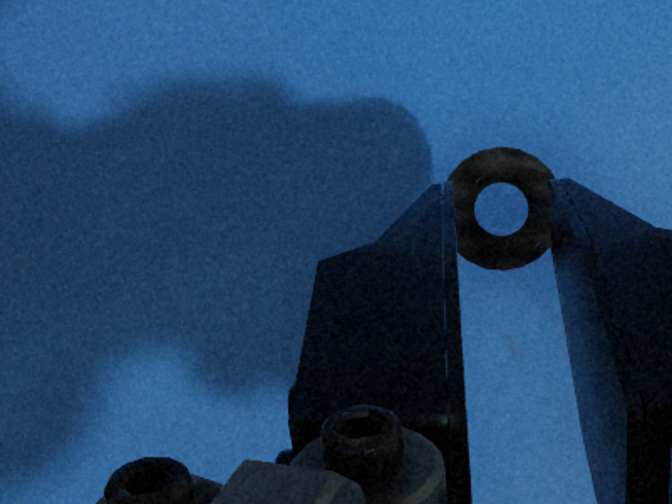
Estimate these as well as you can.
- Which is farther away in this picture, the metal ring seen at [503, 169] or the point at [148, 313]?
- The point at [148, 313]
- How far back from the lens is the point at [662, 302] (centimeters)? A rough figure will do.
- Approximately 9 centimeters
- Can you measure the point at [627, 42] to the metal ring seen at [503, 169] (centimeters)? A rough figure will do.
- Approximately 4 centimeters
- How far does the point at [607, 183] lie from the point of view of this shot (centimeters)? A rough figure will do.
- Approximately 16 centimeters
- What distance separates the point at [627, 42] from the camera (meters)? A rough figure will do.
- Approximately 0.16 meters
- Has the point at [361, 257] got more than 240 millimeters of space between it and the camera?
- No
